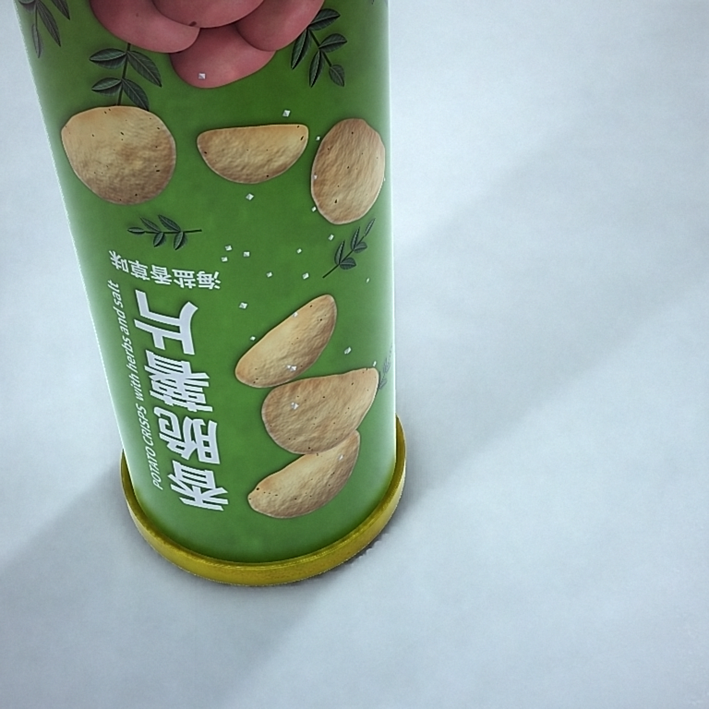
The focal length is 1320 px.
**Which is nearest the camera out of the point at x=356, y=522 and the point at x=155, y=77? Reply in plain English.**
Between the point at x=356, y=522 and the point at x=155, y=77, the one closer to the camera is the point at x=155, y=77.

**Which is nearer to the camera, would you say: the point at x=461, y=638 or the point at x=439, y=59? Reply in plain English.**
Looking at the point at x=461, y=638 and the point at x=439, y=59, the camera sits closer to the point at x=461, y=638.

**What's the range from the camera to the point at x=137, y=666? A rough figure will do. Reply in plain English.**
The estimated depth of the point at x=137, y=666 from the camera is 30 centimeters.

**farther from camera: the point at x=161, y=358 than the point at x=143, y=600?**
no

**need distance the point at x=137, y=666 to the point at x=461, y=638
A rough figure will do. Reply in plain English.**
A straight line from the point at x=137, y=666 to the point at x=461, y=638 would be 7 centimeters long.

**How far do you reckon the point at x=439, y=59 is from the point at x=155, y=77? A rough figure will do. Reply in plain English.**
The vector from the point at x=439, y=59 to the point at x=155, y=77 has a length of 26 centimeters.

